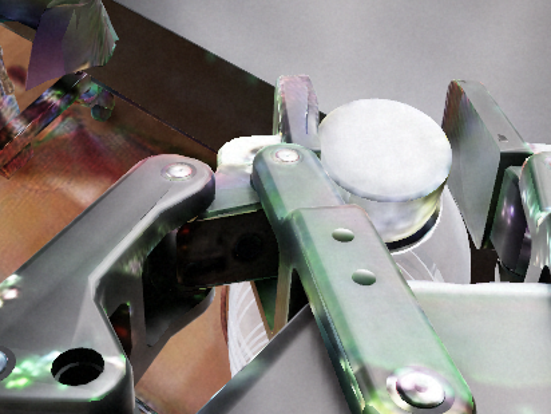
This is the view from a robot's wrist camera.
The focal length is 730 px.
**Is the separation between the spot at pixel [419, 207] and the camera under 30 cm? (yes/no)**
Yes

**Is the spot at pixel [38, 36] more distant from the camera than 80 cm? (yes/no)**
No

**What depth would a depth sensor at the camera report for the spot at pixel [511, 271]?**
13.8 cm

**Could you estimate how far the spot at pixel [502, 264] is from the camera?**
14.0 cm

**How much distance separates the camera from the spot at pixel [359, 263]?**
9.5 cm

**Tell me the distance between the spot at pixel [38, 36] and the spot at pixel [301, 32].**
17.2 cm

